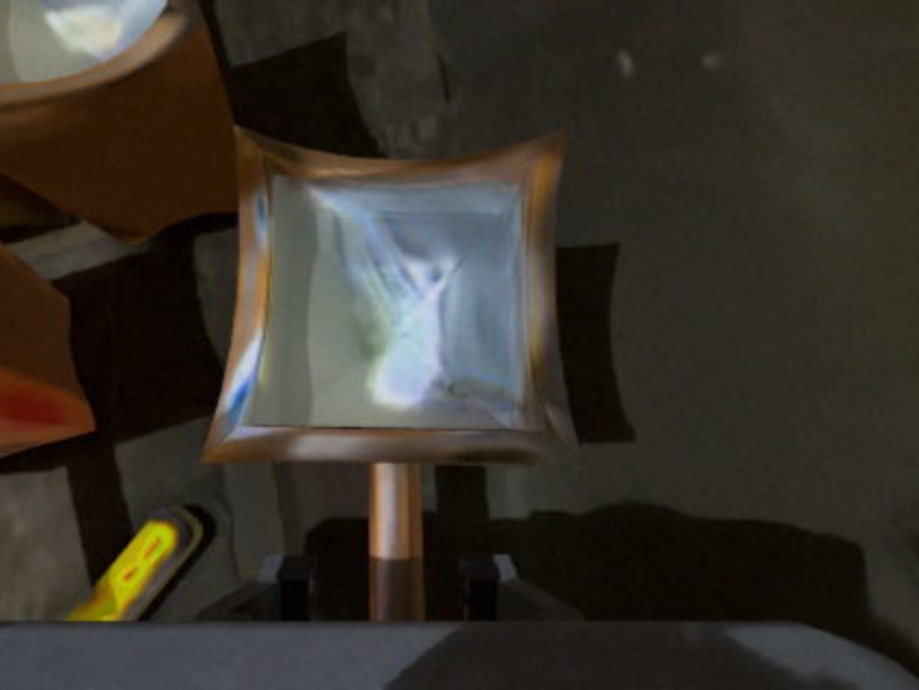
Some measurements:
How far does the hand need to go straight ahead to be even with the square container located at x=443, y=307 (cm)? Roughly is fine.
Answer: 2 centimetres
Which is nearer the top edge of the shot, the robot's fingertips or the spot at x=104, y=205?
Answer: the spot at x=104, y=205
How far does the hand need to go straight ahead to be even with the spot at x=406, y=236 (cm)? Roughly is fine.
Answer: 2 centimetres
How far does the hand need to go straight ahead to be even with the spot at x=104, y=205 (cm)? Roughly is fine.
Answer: 9 centimetres
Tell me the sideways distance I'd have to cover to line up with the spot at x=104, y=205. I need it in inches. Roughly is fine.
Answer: 5 inches left
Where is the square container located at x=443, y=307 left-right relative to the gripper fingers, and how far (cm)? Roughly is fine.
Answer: 2 centimetres right
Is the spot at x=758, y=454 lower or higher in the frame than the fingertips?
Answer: higher
